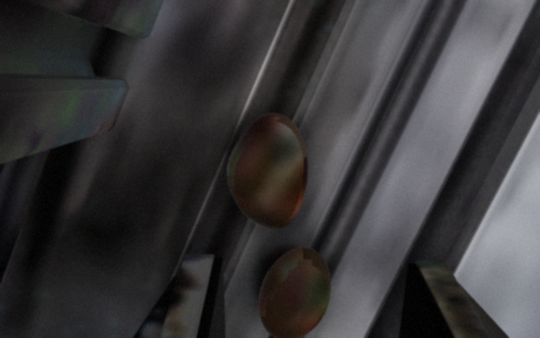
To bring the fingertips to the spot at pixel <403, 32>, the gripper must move 0.017 m right, 0.045 m up and 0.020 m forward.
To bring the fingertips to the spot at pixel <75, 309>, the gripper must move 0.046 m left, 0.008 m down and 0.008 m forward.
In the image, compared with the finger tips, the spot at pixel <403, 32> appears higher.
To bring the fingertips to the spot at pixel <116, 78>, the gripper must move 0.034 m left, 0.038 m up and 0.013 m forward.
